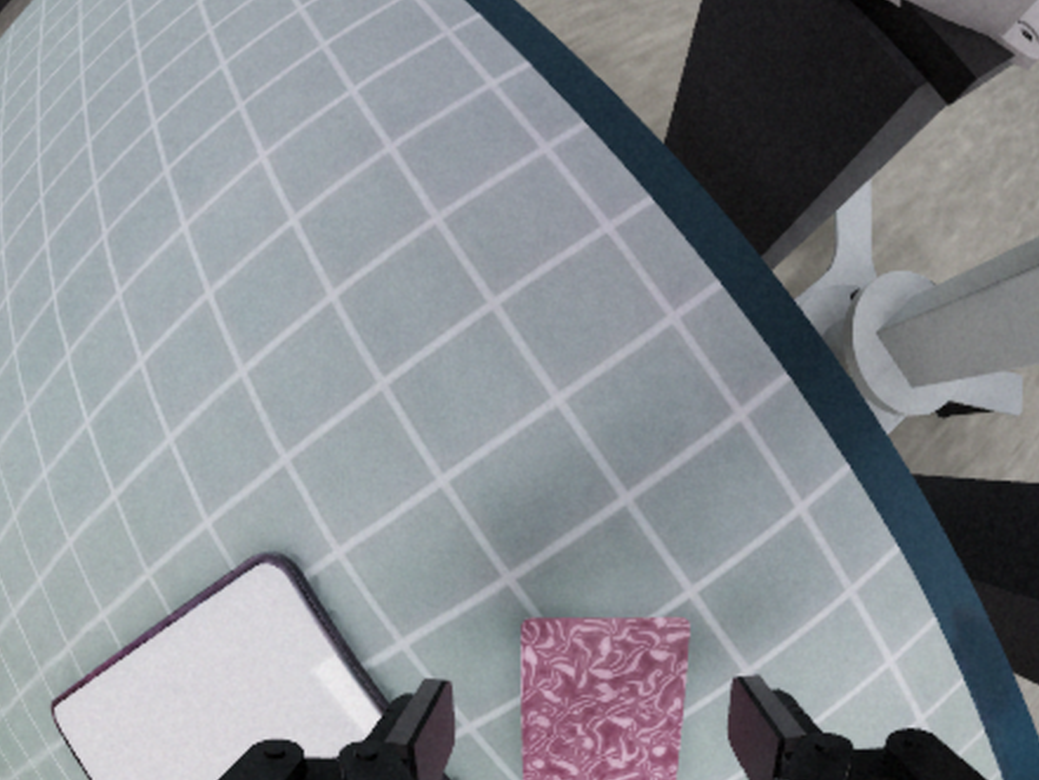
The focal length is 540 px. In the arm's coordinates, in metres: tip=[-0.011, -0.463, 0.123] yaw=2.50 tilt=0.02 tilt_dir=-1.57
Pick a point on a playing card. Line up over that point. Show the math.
Playing card: at (594, 738)
Spot straight below the gripper: (590, 663)
Error right in the picture ≈ 0.001 m
Error up in the picture ≈ -0.030 m
Picture right, in the arm's axes = (cos(yaw), sin(yaw)) = (cos(2.50), sin(2.50)) = (-0.801, 0.598)
Picture up, in the arm's axes = (-sin(yaw), cos(yaw)) = (-0.598, -0.801)
Move = error right * picture right + error up * picture up = 0.001 * (-0.801, 0.598) + (-0.030) * (-0.598, -0.801) = (0.017, 0.025) m
Target = tip + move = (-0.011, -0.463) + (0.017, 0.025) = (0.006, -0.438) m
Length of the move = sqrt(0.017^2 + 0.025^2) = 0.030 m
Already lined up (within 0.02 m)? 0.030 >= 0.02, so no
